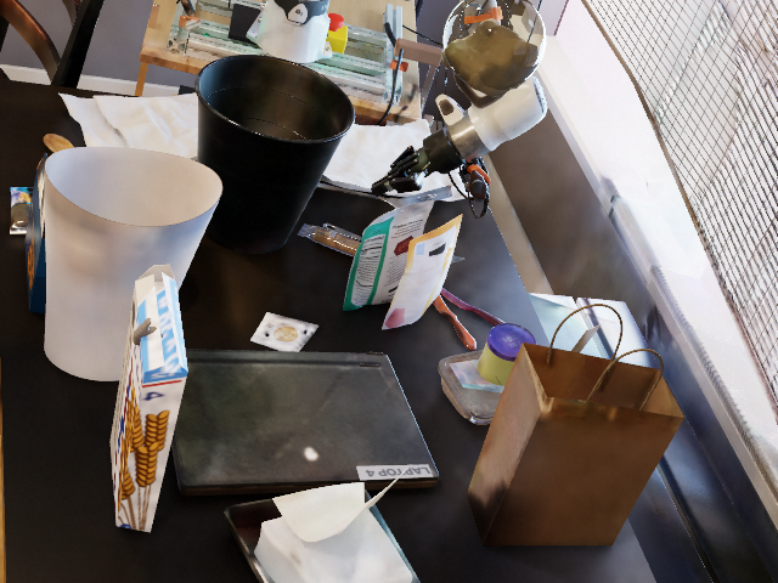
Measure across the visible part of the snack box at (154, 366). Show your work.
Real span ≈ 35.9 cm
Edges: (129, 528), (170, 267)
Apparent span = √((170 - 129)² + (528 - 267)²) = 264 px
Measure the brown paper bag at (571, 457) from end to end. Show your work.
Real span ≈ 34.9 cm
Edges: (537, 545), (623, 329)
Apparent span = √((623 - 537)² + (545 - 329)²) = 232 px
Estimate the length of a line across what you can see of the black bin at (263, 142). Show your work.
Real span ≈ 33.5 cm
Edges: (273, 57), (279, 247)
Apparent span = √((279 - 273)² + (247 - 57)²) = 190 px
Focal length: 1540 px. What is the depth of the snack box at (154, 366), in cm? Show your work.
Depth = focal length · real span / apparent span = 1540 · 35.9 / 264 = 209.4 cm
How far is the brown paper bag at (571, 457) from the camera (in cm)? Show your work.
Depth = focal length · real span / apparent span = 1540 · 34.9 / 232 = 231.7 cm
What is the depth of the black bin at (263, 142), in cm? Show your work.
Depth = focal length · real span / apparent span = 1540 · 33.5 / 190 = 271.5 cm
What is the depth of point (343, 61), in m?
3.310
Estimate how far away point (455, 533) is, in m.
2.263
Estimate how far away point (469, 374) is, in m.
2.476
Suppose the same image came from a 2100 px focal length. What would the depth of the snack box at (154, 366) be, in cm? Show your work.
Depth = focal length · real span / apparent span = 2100 · 35.9 / 264 = 285.6 cm
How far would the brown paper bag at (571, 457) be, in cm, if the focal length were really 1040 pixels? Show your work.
Depth = focal length · real span / apparent span = 1040 · 34.9 / 232 = 156.4 cm
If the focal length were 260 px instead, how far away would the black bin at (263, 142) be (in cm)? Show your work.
Depth = focal length · real span / apparent span = 260 · 33.5 / 190 = 45.8 cm
